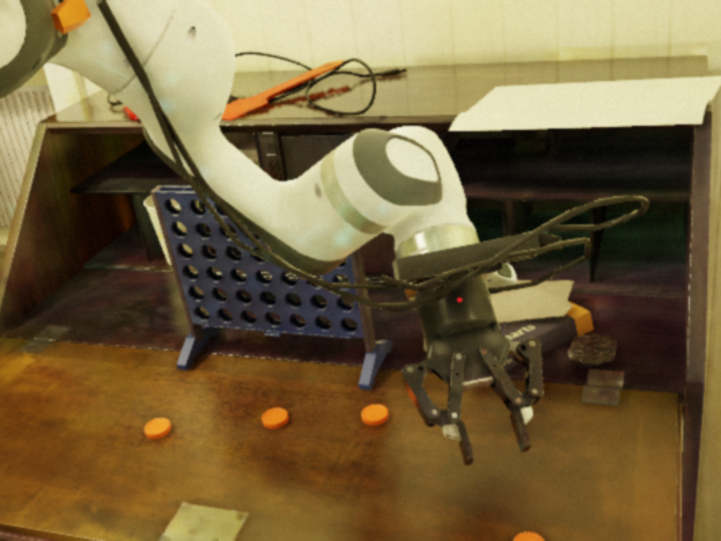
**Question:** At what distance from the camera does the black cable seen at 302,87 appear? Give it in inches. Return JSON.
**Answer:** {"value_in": 52.3}

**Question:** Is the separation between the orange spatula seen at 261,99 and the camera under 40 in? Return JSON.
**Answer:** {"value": false}

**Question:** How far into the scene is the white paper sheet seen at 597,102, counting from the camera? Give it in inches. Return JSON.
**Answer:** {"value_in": 44.9}

